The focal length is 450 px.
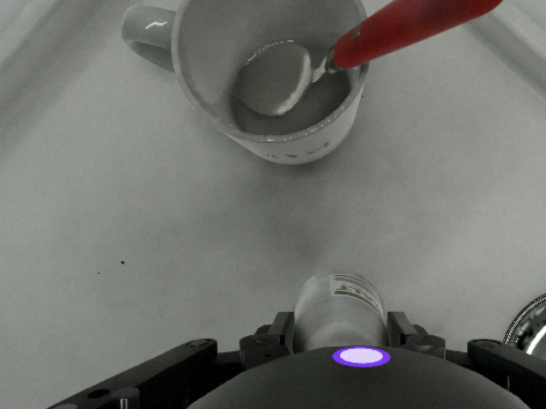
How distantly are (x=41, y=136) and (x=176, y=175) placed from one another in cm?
8.6

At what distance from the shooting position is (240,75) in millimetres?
274

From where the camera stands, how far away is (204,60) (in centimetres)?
22.2

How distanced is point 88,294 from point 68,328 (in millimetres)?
25

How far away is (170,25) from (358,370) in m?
0.186

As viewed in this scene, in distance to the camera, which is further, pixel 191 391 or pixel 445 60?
pixel 445 60

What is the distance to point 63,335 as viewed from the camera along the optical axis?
11.72 inches

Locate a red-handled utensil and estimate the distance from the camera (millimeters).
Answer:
[386,34], 140 millimeters

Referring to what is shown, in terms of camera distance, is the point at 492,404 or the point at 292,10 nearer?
the point at 492,404

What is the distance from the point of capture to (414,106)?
26.7 cm

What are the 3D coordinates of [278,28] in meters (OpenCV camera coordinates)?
(0.004, -0.101, 0.258)

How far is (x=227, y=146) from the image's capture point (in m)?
0.282

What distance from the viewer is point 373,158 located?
0.271 m

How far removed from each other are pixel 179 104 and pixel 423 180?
0.517 ft

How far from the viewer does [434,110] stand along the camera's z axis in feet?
0.872

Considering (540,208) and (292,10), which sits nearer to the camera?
(292,10)

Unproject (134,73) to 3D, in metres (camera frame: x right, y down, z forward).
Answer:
(-0.083, -0.081, 0.290)

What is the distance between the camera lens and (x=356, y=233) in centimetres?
27.2
